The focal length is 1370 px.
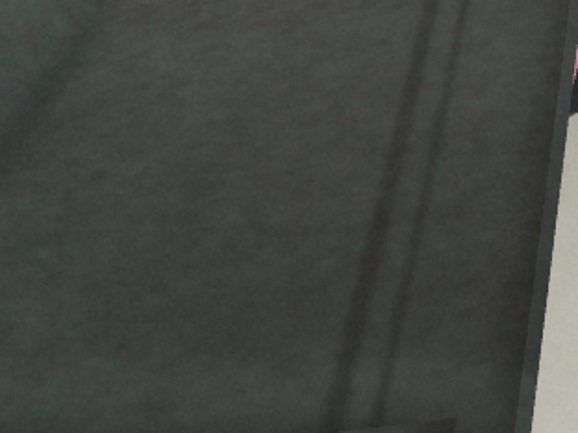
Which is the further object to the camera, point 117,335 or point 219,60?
point 219,60

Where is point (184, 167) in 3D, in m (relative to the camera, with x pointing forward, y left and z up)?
(0.166, 0.013, 0.006)

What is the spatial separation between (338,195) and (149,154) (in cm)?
2.7

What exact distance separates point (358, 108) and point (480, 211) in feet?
0.08

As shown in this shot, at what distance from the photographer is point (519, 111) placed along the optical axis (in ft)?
0.52

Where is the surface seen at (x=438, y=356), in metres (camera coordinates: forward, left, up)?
(0.136, -0.015, -0.014)

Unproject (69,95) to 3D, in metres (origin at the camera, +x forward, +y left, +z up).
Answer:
(0.182, 0.029, 0.016)

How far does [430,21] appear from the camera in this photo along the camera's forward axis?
174 millimetres

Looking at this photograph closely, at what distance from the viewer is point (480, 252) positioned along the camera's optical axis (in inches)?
5.69

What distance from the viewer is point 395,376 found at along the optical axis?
0.446 feet

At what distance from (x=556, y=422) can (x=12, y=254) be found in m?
0.25

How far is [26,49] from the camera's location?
185mm

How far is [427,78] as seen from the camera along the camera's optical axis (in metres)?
0.17

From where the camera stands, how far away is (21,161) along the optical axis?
0.17 meters

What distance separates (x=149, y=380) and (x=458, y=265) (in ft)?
0.11

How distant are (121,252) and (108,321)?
1.0 cm

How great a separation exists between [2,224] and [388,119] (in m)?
0.05

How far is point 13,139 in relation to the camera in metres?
0.18

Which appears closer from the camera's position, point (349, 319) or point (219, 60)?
point (349, 319)

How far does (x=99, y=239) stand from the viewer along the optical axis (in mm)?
161
